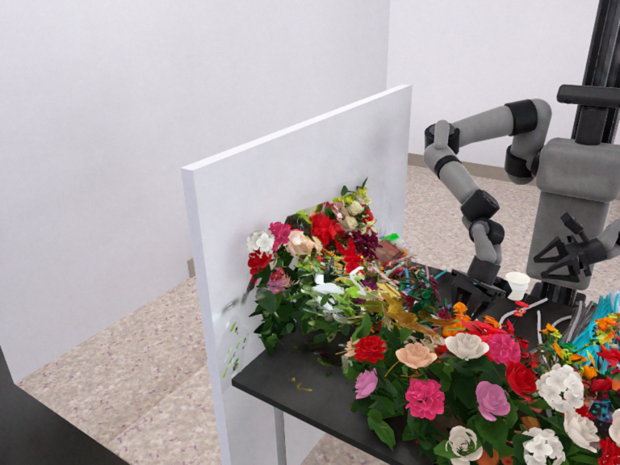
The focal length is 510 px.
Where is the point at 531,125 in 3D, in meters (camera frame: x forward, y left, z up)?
(1.305, -0.572, 0.276)

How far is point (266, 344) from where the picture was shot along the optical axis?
1.072m

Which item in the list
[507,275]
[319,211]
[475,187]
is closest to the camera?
[475,187]

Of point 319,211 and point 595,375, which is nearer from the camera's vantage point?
point 595,375

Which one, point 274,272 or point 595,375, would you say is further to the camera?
point 274,272

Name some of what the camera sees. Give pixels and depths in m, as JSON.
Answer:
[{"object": "artificial flowers", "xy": [462, 429], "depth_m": 0.789}]

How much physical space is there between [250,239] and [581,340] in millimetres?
676

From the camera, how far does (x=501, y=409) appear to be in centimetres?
73.5

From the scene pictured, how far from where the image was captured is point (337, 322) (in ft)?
3.311

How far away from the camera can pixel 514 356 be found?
757 mm

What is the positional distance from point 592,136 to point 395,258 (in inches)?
22.95

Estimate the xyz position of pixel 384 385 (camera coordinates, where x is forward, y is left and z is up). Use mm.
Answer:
(856, -127, -259)

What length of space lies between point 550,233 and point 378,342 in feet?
2.606

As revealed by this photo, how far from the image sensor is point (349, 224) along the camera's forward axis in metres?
1.226

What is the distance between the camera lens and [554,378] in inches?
28.79

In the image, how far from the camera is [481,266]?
1.033 m

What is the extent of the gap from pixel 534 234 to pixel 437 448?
862 millimetres

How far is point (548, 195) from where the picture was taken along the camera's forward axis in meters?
1.372
